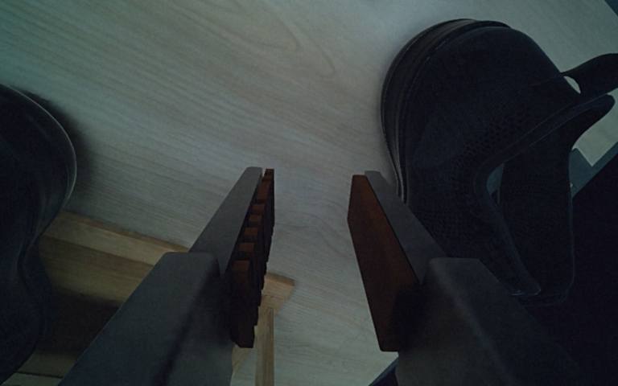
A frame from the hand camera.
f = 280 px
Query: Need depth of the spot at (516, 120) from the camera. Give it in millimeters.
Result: 109mm or so.
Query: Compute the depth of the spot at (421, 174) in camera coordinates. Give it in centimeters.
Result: Maybe 16.5cm.
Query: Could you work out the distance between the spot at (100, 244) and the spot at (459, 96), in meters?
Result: I'd say 0.268m.
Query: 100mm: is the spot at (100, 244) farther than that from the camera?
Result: yes
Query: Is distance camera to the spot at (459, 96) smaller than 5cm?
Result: no
